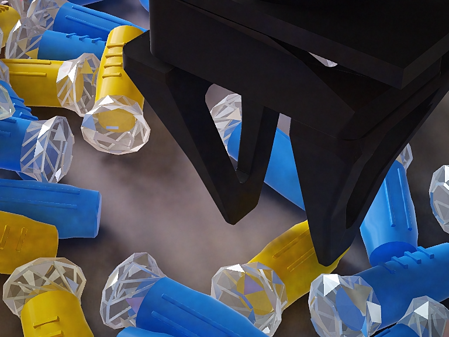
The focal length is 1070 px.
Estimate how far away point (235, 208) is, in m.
0.355
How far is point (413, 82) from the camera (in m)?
0.286
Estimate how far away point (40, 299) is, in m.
0.327
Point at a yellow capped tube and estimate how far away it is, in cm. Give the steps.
Position in the image: (48, 313)
Opposite edges: (3, 297), (80, 297)
Span in pixels = 80 - 3 = 77 px
True span ~ 2.4 cm
Depth = focal length * true span / span in pixels = 1070 * 2.4 / 77 = 33.4 cm
